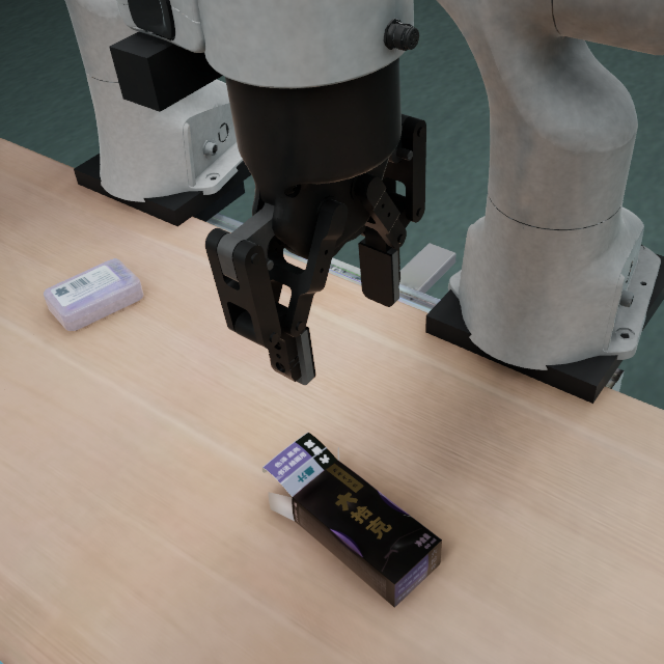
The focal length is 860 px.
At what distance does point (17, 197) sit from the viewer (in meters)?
1.048

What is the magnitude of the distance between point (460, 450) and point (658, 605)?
191 mm

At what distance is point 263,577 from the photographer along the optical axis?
0.643 metres

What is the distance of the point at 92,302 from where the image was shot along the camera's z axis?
856mm

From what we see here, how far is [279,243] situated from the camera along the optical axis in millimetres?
407

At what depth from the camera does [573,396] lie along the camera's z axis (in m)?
0.759

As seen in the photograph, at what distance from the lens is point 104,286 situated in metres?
0.873

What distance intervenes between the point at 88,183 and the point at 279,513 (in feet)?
1.806

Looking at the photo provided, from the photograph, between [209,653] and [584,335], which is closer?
[209,653]

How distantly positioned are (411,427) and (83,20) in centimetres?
53.0

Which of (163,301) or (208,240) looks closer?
(208,240)

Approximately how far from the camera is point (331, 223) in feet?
1.285

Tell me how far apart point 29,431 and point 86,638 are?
0.721 feet

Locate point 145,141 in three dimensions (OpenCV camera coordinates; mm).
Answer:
(-207, -211, 957)

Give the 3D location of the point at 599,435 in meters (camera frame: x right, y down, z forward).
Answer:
(0.225, 0.087, 0.725)

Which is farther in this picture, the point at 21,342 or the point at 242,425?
the point at 21,342

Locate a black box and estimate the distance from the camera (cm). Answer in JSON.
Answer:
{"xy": [329, 497], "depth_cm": 65.3}

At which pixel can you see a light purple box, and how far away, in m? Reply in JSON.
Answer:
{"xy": [81, 307], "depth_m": 0.851}

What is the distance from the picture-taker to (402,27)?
12.82 inches
